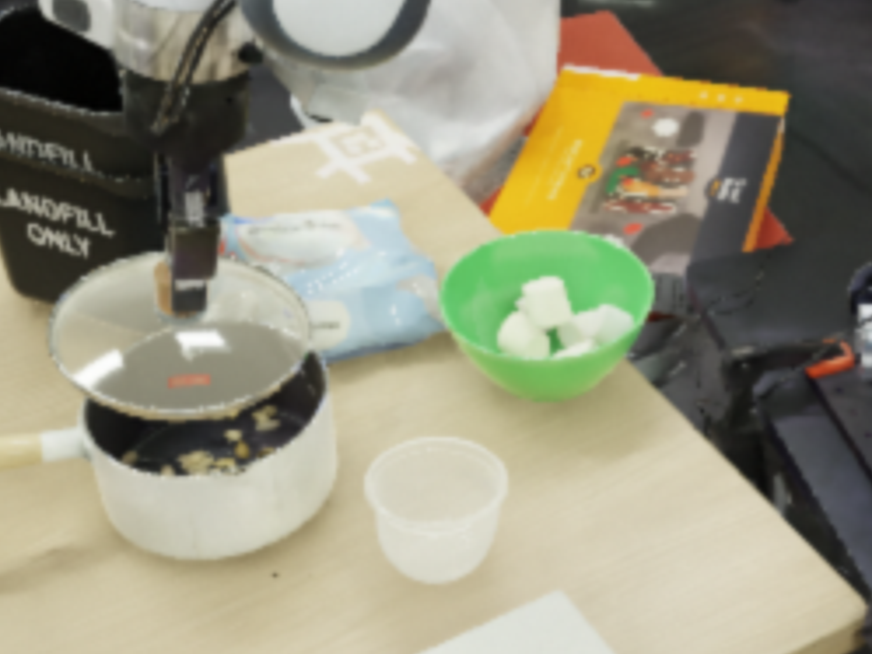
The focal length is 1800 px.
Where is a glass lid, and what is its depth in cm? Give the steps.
Pixel: (131, 365)
Edge pixels: (45, 335), (310, 335)
Size in pixels = 310 - 45 = 265 px
True size ~ 16.8 cm
Distance = focal length * true size / size in pixels = 1800 * 16.8 / 265 = 114.1 cm
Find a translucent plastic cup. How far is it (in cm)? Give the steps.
Pixel: (418, 498)
Edge pixels: (436, 437), (436, 583)
Size in pixels = 583 - 437 = 146 px
True size ~ 9.8 cm
Distance = focal length * true size / size in pixels = 1800 * 9.8 / 146 = 120.8 cm
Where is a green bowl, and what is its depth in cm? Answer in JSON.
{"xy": [481, 281], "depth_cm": 136.2}
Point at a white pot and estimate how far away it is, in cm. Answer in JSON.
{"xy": [183, 498], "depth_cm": 115.1}
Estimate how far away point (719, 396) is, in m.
1.85
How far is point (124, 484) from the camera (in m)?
1.16
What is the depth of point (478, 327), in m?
1.35
